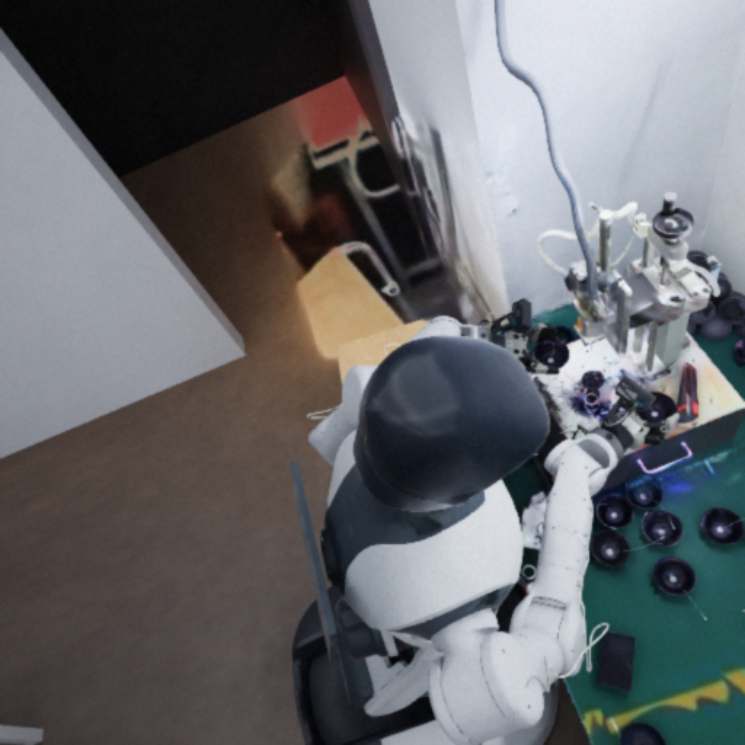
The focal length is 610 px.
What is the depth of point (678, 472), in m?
1.368
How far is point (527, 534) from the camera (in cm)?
138.4
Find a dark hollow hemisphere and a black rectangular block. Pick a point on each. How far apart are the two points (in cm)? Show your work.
Dark hollow hemisphere: pixel (661, 527), depth ≈ 131.1 cm
Black rectangular block: pixel (617, 646), depth ≈ 119.8 cm
Difference in the image plane ≈ 24.9 cm
Depth difference = 131.1 − 119.8 = 11.3 cm
Straight-line distance = √(difference in the image plane² + depth difference²) = √(24.9² + 11.3²) = 27.3 cm
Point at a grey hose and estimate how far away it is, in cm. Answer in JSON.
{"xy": [515, 73], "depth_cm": 96.6}
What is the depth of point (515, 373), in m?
0.664
